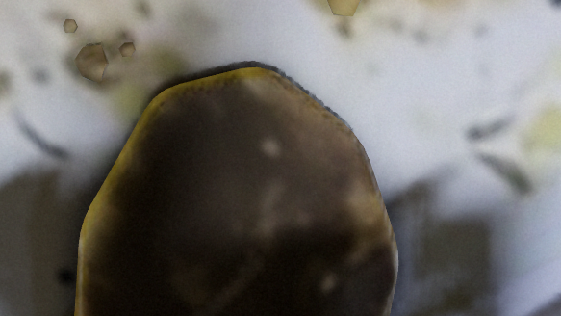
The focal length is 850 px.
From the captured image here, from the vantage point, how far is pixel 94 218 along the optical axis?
0.196 m

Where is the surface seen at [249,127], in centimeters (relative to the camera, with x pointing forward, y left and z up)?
(19.2, 0.7, 0.7)

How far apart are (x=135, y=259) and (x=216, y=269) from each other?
1.9 centimetres

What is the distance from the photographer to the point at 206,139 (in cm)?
19.2

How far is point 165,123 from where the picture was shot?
193 mm

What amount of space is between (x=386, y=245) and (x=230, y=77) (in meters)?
0.052

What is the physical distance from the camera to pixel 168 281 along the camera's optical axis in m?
0.194

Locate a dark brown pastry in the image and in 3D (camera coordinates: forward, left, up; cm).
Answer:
(250, 260), at (19.3, 0.7, -2.3)

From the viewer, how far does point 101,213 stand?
195 millimetres

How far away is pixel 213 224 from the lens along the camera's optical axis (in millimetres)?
193

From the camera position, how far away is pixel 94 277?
0.645 feet

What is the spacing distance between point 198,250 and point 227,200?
1.3cm

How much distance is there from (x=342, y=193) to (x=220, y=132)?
31 millimetres

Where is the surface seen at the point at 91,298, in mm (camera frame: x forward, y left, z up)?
(197, 44, -32)

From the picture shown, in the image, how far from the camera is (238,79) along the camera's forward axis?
19.3 centimetres
